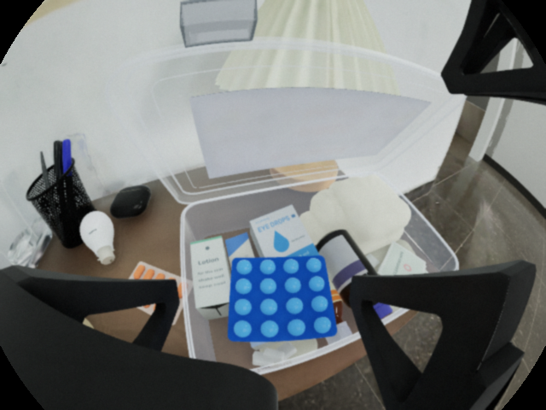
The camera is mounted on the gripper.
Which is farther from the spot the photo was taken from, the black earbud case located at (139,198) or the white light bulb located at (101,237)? the black earbud case
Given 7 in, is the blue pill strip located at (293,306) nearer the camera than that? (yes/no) yes
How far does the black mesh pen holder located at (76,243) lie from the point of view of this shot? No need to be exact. 8 in
